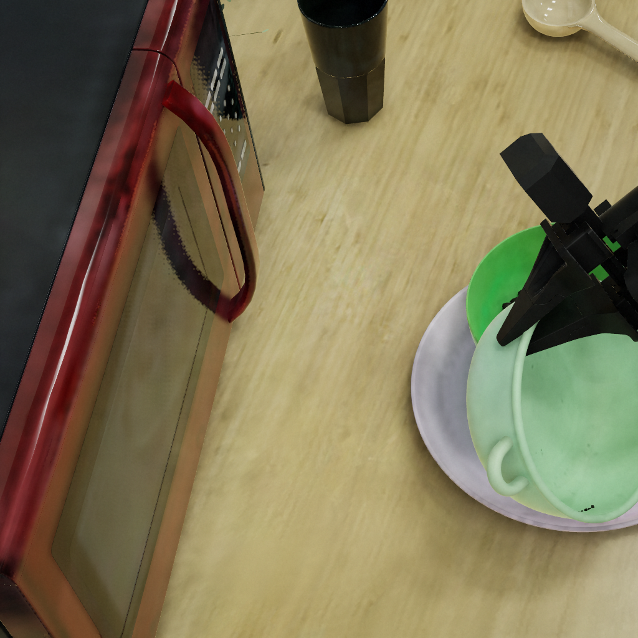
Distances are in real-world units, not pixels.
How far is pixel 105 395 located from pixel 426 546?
30.3cm

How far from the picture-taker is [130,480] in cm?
93.9

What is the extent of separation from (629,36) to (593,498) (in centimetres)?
51.8

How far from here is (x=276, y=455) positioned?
3.690 feet

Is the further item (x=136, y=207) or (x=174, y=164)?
(x=174, y=164)

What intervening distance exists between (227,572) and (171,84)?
1.172 feet

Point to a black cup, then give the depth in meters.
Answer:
(344, 57), 1.232 meters

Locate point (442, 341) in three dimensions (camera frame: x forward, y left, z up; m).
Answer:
(1.158, -0.097, -0.018)

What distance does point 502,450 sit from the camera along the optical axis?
886 mm

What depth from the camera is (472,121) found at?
4.276 feet

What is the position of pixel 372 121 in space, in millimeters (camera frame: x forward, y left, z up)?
(1315, -48, 177)

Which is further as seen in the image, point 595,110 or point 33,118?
point 595,110

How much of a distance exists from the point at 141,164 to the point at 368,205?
0.37m

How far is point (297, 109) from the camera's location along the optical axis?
133.1cm

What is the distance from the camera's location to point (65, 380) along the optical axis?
0.83 meters

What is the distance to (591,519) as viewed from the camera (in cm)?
92.3

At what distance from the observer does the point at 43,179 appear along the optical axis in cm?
91.6
